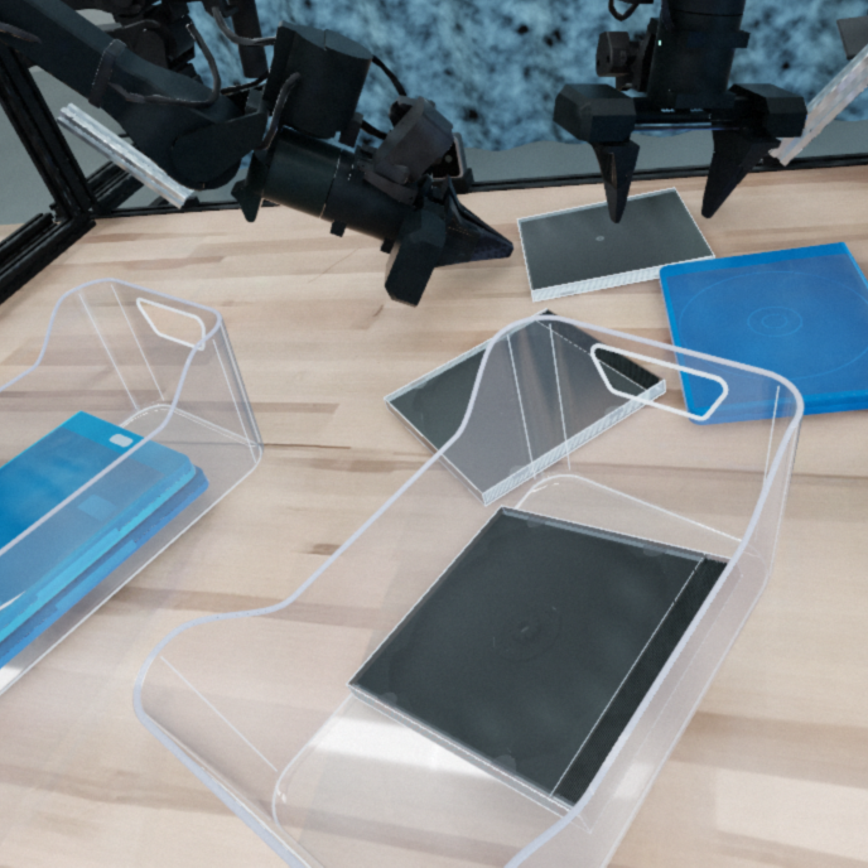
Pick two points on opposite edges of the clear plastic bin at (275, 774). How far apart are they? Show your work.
Physical size ≈ 29.6 cm
Edges: (275, 852), (789, 382)
Size in the image = √((789 - 275)² + (852 - 382)²) = 696 px
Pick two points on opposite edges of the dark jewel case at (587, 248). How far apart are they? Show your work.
Physical size ≈ 14.2 cm
Edges: (525, 261), (697, 226)
Size in the image = √((697 - 525)² + (261 - 226)²) = 176 px
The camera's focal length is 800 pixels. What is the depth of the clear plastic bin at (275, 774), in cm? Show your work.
Depth = focal length × physical size / size in the image = 800 × 29.6 / 696 = 34.0 cm
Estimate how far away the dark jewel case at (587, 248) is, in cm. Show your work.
Depth = focal length × physical size / size in the image = 800 × 14.2 / 176 = 64.5 cm
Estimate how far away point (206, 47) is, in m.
0.586
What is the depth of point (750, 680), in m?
0.356
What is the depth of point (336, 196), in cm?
60.3
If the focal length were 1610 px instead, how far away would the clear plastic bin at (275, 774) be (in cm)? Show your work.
Depth = focal length × physical size / size in the image = 1610 × 29.6 / 696 = 68.5 cm
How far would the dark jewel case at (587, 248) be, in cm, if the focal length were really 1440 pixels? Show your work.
Depth = focal length × physical size / size in the image = 1440 × 14.2 / 176 = 116.2 cm
